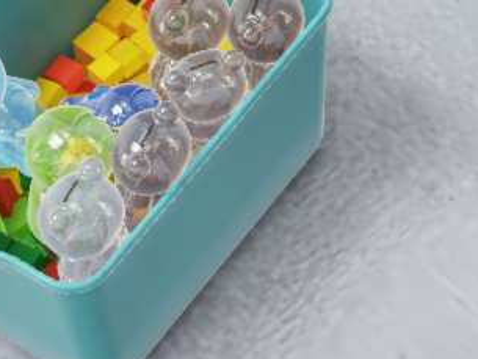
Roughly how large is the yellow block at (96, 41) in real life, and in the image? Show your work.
Physical span ≈ 4.2 cm
Edges: (79, 57), (109, 30)
Span in the image = √((109 - 79)² + (57 - 30)²) = 40 px
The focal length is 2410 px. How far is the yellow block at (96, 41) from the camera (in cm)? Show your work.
Depth = focal length × physical span / span in the image = 2410 × 4.2 / 40 = 253.1 cm
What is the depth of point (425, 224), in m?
2.39
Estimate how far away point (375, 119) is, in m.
2.46
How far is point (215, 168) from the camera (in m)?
2.21
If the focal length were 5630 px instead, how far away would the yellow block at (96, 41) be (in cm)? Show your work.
Depth = focal length × physical span / span in the image = 5630 × 4.2 / 40 = 591.1 cm
